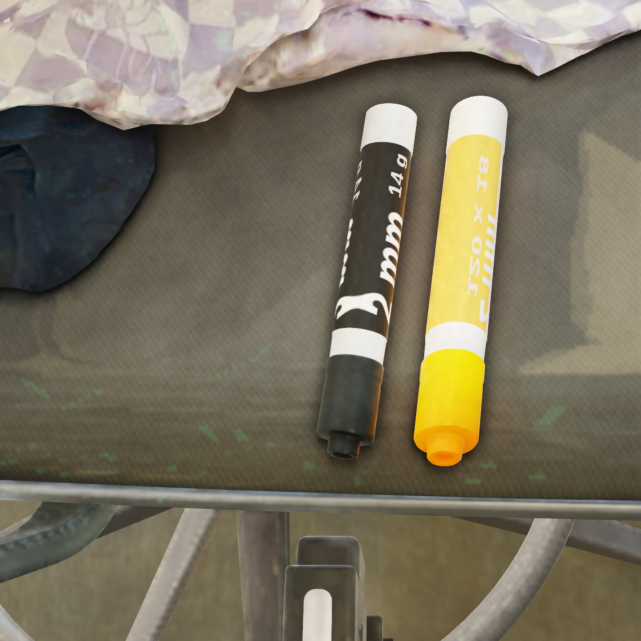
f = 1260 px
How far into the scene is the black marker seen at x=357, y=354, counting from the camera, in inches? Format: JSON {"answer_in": 14.1}
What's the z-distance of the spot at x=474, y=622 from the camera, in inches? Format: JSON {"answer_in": 33.2}
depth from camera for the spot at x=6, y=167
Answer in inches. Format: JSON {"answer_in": 15.2}
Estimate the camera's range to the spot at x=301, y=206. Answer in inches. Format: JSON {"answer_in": 16.0}
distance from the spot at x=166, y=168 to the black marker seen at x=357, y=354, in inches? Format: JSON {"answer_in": 4.1}
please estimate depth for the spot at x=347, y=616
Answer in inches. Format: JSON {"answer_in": 10.6}
